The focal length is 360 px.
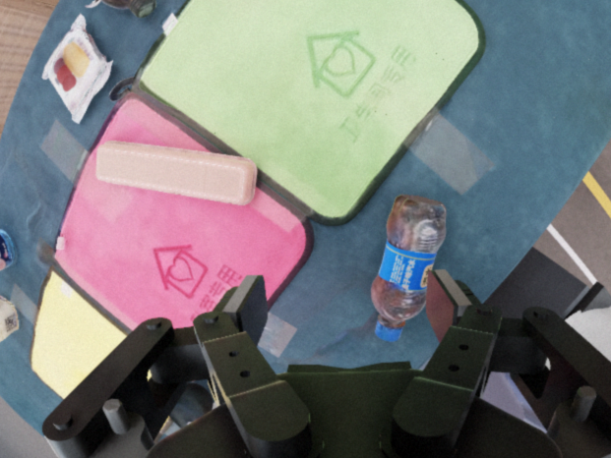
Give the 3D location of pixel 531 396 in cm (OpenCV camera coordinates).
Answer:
(6.7, 5.1, 8.3)

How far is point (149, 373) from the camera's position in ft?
1.559

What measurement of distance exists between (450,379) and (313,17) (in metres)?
0.363

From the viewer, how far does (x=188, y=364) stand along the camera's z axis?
104 mm

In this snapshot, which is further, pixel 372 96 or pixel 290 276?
pixel 290 276

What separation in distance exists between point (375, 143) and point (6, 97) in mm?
1215

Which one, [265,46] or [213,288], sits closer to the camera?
[265,46]

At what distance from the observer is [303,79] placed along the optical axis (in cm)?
34.4

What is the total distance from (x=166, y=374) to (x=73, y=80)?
1.360ft

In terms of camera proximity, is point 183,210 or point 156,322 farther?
point 183,210

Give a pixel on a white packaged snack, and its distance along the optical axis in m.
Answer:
(67, 67), 0.340 m

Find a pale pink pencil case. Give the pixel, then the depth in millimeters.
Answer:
[211, 174], 353 millimeters

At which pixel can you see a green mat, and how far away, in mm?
(264,78), 348 mm

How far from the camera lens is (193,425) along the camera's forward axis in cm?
6.4

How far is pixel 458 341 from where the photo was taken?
0.078 metres

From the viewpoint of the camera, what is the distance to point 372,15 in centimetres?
31.8

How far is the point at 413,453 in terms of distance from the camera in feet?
0.163

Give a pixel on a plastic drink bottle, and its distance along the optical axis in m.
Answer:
[423, 230], 0.314 m

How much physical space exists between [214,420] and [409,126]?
1.113 feet

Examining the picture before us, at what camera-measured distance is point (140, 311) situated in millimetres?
443

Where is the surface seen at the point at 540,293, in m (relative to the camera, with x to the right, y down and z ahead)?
(0.353, 0.099, 0.449)

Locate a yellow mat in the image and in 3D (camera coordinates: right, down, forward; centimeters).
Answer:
(70, 321), at (-37.8, 14.7, 47.2)
